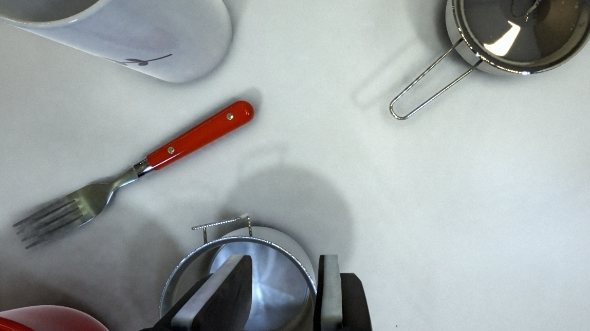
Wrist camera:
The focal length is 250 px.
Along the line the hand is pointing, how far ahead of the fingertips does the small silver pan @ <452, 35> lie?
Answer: 0.092 meters along the approach axis.
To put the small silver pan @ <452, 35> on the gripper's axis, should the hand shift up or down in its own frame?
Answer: You'd move up.
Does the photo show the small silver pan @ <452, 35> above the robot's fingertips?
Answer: Yes.
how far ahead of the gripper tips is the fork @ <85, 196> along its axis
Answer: About 0.104 meters along the axis.
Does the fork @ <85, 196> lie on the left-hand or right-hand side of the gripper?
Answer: Hmm, left.
